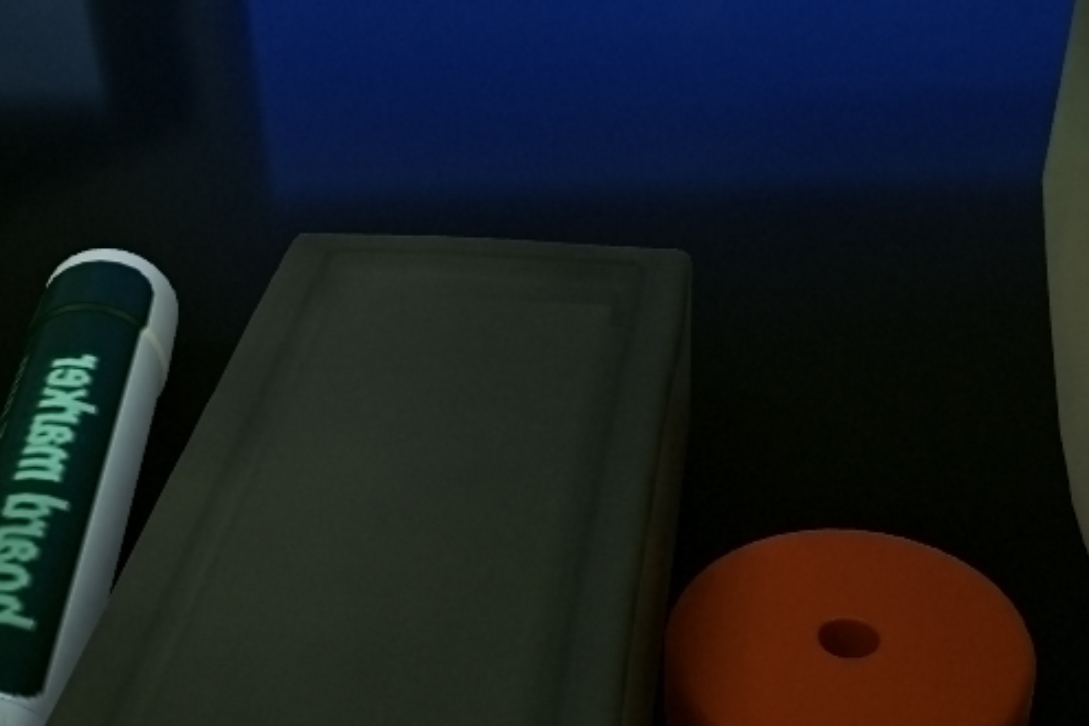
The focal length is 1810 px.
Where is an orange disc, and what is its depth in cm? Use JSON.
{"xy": [854, 676], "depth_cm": 17.5}
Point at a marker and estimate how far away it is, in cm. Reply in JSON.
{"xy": [84, 403], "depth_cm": 20.4}
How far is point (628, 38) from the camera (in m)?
0.33
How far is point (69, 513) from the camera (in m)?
0.19
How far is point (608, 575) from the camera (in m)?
0.17
